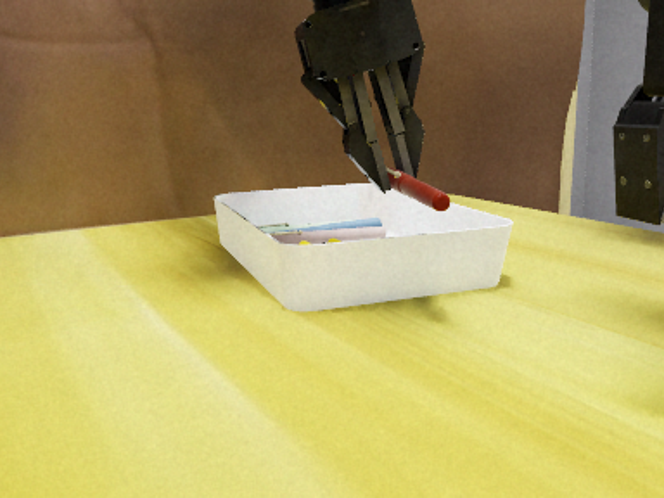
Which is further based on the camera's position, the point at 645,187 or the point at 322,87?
the point at 322,87

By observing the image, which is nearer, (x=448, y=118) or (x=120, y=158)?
(x=120, y=158)

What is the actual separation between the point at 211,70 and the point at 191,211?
175 mm

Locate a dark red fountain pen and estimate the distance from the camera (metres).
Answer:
(433, 197), 0.416 metres

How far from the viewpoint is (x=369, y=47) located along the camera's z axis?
0.479m

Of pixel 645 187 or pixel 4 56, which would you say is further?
pixel 4 56

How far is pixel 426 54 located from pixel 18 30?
506 mm

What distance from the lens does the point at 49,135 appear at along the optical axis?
30.52 inches

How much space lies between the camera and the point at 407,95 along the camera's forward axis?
0.508m

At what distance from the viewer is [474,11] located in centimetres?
95.9

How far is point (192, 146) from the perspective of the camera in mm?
849

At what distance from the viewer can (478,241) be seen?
500 mm

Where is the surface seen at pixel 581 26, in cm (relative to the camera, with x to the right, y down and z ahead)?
(37.5, -33.3, 104.1)

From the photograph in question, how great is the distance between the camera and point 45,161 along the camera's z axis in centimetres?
78.0

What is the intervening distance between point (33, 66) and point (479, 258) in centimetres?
53.3

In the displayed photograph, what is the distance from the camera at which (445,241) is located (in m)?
0.491

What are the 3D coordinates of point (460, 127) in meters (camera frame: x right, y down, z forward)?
(0.186, -0.176, 1.004)

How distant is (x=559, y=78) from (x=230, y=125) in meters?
0.517
